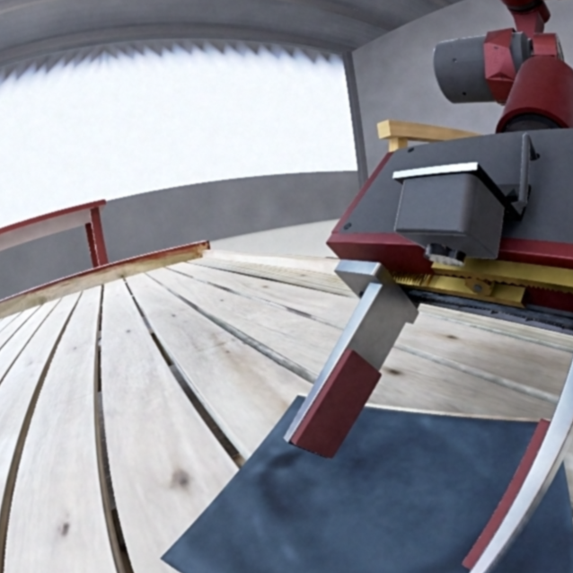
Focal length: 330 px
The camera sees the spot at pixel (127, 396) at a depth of 22.0 centimetres.
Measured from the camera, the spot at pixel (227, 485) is 12.4 centimetres away.
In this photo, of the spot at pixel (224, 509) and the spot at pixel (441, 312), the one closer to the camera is the spot at pixel (224, 509).
